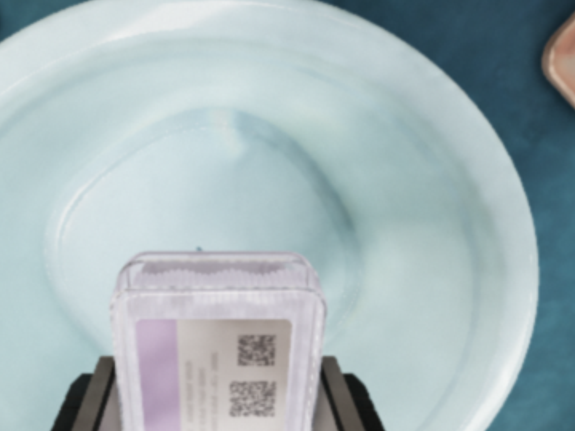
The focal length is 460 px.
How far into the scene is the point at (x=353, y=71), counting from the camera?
15.0 cm.
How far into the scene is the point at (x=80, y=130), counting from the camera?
18.4 cm.
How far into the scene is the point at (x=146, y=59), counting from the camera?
14.8 cm.
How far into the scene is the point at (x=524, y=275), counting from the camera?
18.4 cm.
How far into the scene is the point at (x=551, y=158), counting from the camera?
26.1 cm.
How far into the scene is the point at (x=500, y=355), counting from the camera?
19.6 cm.
